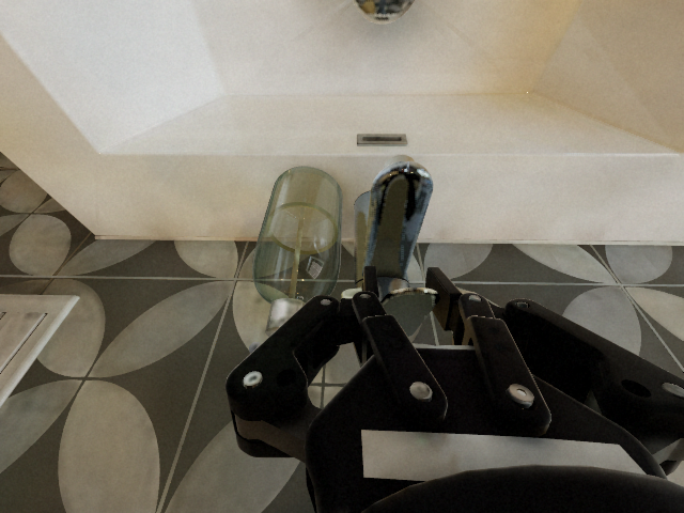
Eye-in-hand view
Input: What distance separates pixel (388, 284) from the camera? Answer in mm. Just the number.
Output: 205
Input: At what distance from the camera does the clear glass soap dispenser at (313, 227) appear? Answer in mm. Just the number.
Output: 206
Input: Compared with pixel (221, 390), is the chrome tap at (402, 199) closer to the camera?
Output: yes
Input: What's the depth of pixel (416, 342) in this frame? Answer in mm. Just the number.
Output: 259
Input: Tell me how far into the scene pixel (119, 298) sits, measured from the camera. Answer in mm. Just the number.
Output: 294
Input: In terms of distance from the camera, does pixel (26, 510) exceed pixel (338, 80)?
Output: no
Input: Can you tell how far pixel (211, 233) is from the camera? Answer in mm. Just the number.
Output: 340
